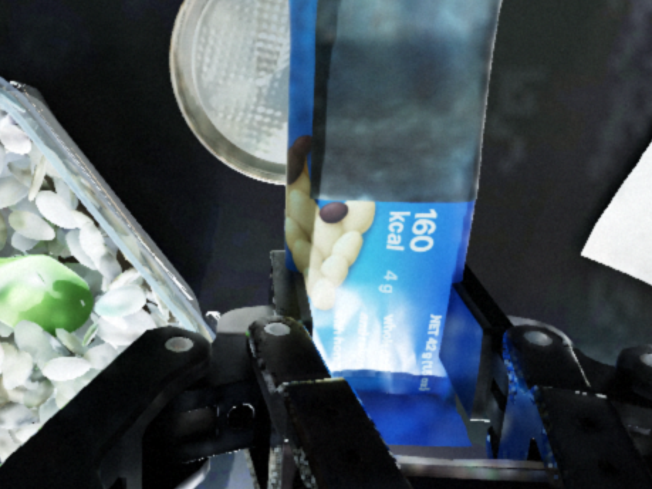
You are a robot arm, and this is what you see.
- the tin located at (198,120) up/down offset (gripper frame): up by 1.2 inches
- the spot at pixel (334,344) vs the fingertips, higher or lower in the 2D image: lower
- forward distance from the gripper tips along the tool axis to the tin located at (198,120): 2.5 inches
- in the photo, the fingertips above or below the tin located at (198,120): below
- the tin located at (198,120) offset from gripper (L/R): left by 1.9 inches
